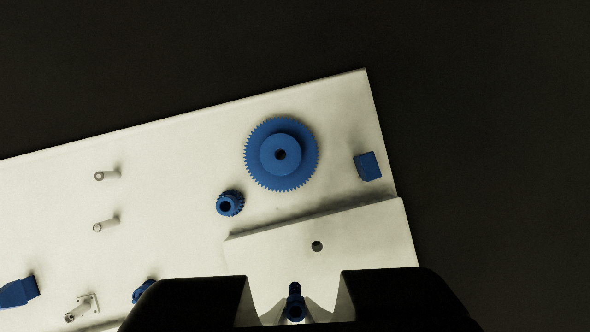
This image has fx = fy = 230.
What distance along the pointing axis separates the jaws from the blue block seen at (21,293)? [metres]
Approx. 0.04 m.
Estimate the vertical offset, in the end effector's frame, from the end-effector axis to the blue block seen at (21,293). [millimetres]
Shift 32 mm down.
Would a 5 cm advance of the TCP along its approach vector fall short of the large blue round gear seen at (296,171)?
Yes
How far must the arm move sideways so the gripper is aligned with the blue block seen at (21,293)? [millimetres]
Approximately 220 mm left.
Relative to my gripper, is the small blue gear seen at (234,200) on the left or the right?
Easy: left.
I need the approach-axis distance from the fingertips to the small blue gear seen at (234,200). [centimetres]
About 6 cm.
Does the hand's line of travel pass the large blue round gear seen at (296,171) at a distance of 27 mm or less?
No
